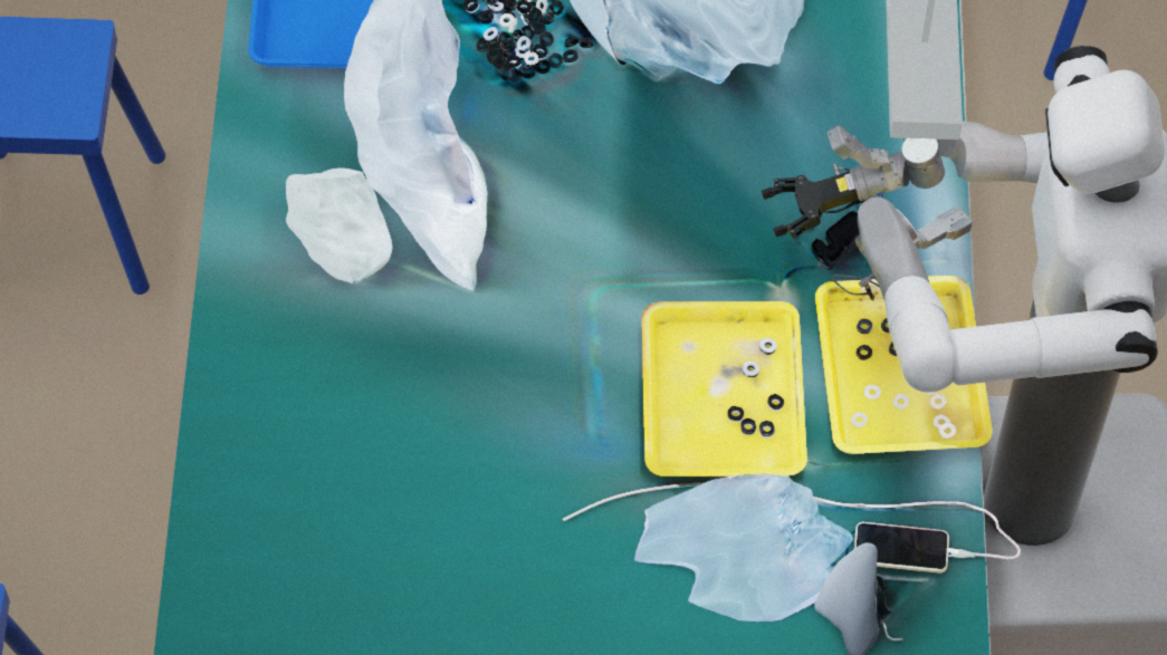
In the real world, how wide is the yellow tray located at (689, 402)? About 0.26 m.
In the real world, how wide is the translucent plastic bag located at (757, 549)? About 0.28 m.
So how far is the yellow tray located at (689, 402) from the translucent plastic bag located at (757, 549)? approx 0.30 m
